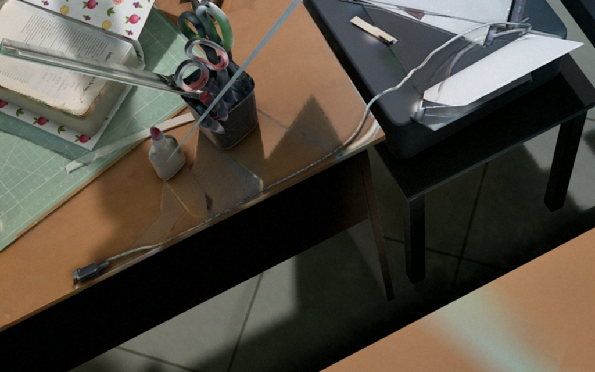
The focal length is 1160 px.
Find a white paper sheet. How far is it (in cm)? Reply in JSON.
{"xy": [525, 51], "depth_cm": 175.1}
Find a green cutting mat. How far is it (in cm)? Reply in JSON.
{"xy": [28, 192], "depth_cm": 162.3}
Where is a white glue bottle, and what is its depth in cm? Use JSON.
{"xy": [165, 172], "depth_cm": 159.3}
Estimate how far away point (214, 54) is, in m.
1.561
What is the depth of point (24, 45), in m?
1.384
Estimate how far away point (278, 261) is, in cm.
185.3
